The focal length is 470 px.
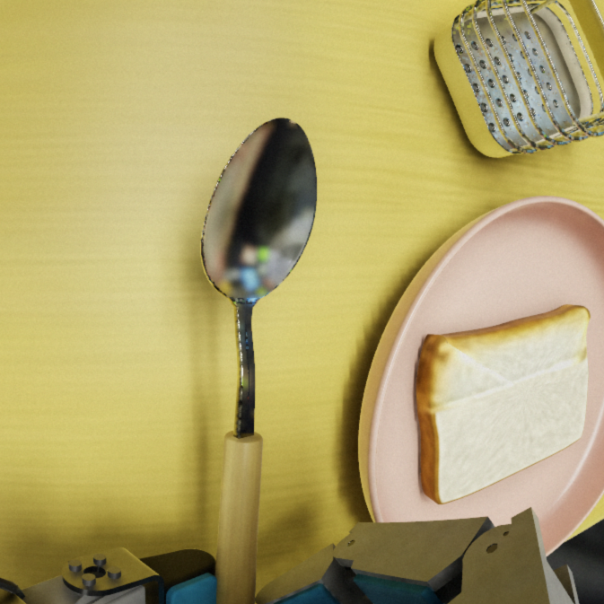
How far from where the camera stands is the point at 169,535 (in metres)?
0.188

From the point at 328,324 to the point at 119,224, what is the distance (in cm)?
9.6

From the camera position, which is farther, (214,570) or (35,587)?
(214,570)

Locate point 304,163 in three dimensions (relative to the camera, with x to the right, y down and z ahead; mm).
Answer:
(1, -38, 126)

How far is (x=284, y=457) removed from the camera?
7.98 inches

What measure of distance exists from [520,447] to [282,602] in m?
0.159

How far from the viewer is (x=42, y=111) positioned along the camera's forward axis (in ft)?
0.510

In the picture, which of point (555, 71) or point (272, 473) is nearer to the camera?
point (555, 71)

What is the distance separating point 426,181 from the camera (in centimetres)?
21.5

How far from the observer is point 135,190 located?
0.172m

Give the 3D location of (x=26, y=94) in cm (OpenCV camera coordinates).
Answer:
(-10.9, -8.1, 15.2)

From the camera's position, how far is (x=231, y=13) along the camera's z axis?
0.177 metres

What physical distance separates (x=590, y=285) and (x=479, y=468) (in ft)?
0.435

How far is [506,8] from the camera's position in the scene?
15.3cm

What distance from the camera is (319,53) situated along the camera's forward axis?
192 millimetres

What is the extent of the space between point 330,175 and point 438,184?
0.058 meters

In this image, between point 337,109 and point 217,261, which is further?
point 337,109

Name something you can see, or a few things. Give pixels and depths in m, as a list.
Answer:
- spoon (265,224): 0.131 m
- wire basket (525,90): 0.219 m
